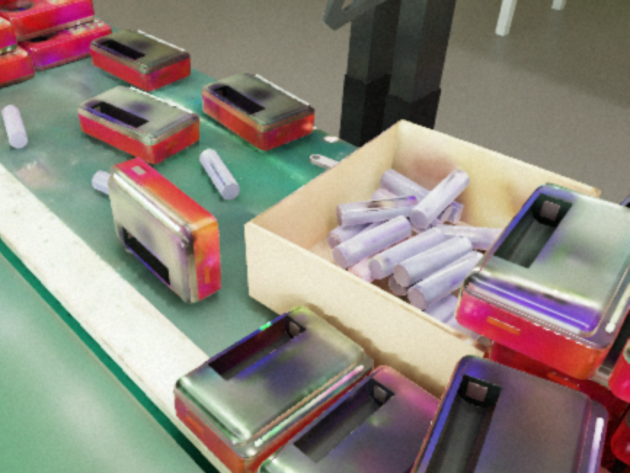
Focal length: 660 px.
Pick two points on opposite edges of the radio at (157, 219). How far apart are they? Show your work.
Actual size ~ 12.1 cm
Endpoints: (110, 175), (221, 279)
Size in the image = sqrt((221 - 110)**2 + (279 - 175)**2) = 152 px
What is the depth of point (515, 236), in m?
0.37
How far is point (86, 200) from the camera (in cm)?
60.3
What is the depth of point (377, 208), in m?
0.53
